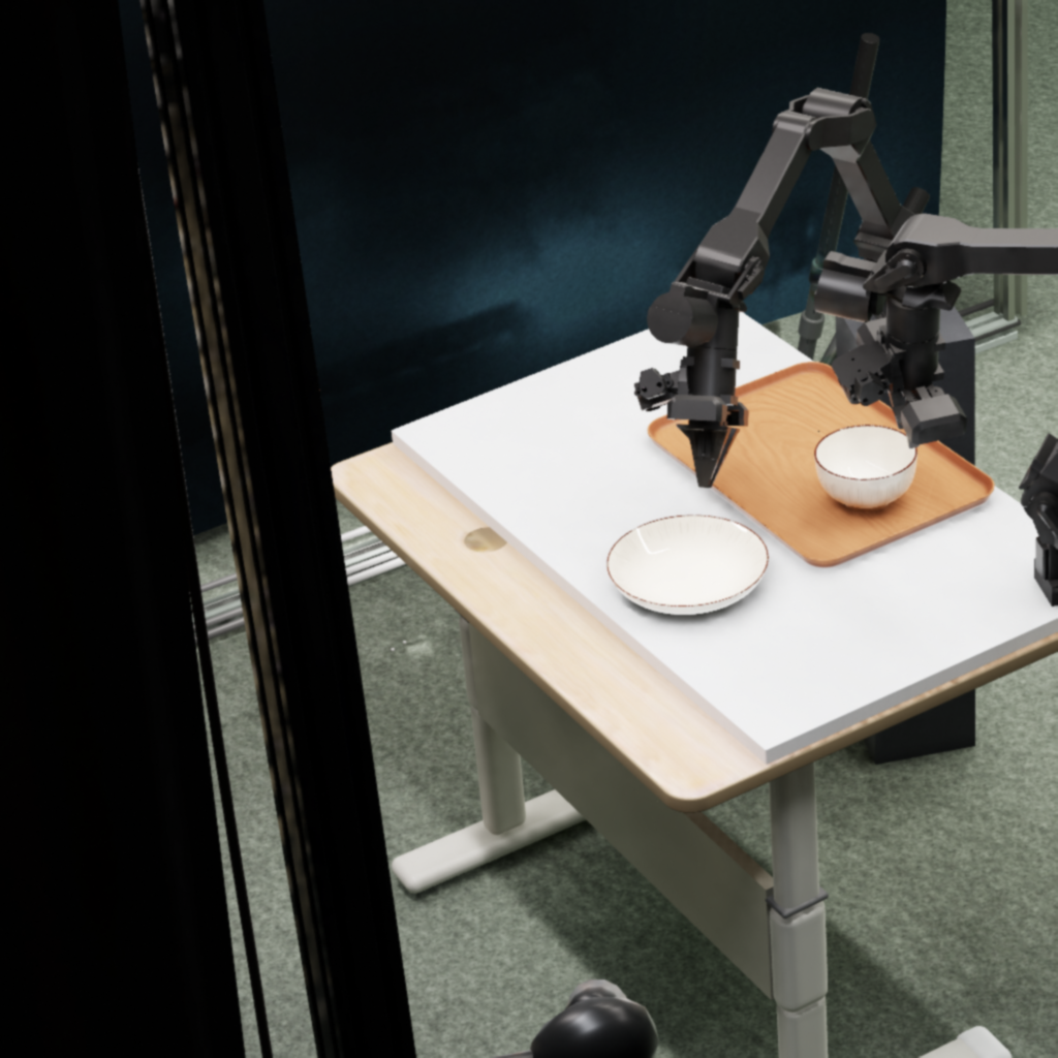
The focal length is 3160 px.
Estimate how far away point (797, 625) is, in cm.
344.7
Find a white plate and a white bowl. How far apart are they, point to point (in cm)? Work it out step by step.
White plate: pixel (672, 562), depth ≈ 355.3 cm
White bowl: pixel (869, 483), depth ≈ 355.2 cm
Offset in the image plane ≈ 23.9 cm
Depth offset = 355.3 - 355.2 = 0.1 cm
Straight-line distance = √(offset in the image plane² + depth offset²) = √(23.9² + 0.1²) = 23.9 cm
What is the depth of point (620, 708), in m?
3.38
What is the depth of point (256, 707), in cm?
449.9
